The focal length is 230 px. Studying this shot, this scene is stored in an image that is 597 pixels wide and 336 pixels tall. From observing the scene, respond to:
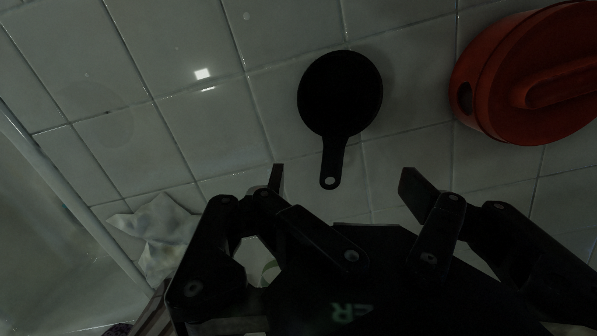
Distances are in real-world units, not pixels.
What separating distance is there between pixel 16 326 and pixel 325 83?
79.3cm

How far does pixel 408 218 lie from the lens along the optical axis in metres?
0.342

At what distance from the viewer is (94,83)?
259mm

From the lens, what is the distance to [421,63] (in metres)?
0.250

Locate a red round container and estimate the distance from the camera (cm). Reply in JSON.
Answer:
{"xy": [535, 76], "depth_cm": 19.8}

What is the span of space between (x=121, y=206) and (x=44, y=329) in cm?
43.4

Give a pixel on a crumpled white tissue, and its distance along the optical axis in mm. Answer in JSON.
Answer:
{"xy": [171, 223], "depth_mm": 332}

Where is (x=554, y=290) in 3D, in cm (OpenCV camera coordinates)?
(8.0, 3.8, 7.2)

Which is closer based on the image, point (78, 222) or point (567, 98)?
point (567, 98)

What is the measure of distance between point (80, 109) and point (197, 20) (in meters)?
0.178

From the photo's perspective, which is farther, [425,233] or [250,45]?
[250,45]

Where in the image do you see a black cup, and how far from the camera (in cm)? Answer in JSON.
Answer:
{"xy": [345, 87], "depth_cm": 25.9}

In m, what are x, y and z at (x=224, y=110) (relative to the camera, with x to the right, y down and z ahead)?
(-0.087, -0.067, 0.272)

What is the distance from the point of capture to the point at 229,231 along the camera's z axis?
0.375 ft

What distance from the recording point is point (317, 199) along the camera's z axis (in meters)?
0.327

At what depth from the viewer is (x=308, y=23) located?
0.768ft

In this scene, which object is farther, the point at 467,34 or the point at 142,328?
the point at 142,328

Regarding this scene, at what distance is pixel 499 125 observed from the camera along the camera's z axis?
0.219m

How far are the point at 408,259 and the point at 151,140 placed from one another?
1.019 feet

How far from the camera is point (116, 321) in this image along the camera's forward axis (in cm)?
46.3

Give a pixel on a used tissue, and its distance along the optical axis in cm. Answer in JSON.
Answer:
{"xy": [161, 255], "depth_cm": 34.3}
